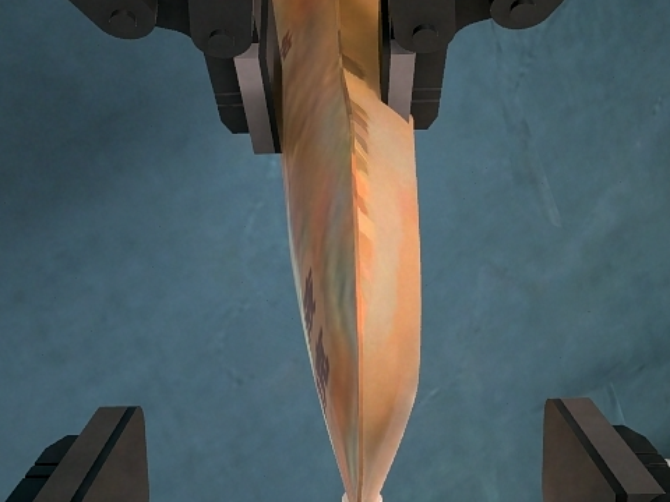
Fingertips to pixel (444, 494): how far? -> Looks like 0.310 m.
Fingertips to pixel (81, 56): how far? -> Looks like 0.251 m.
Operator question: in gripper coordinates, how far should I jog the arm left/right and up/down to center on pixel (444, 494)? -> Go 0.056 m right and 0.149 m down.
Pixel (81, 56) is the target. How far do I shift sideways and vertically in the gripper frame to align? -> Move 0.105 m left and 0.071 m up.
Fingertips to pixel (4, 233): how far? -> Looks like 0.236 m.
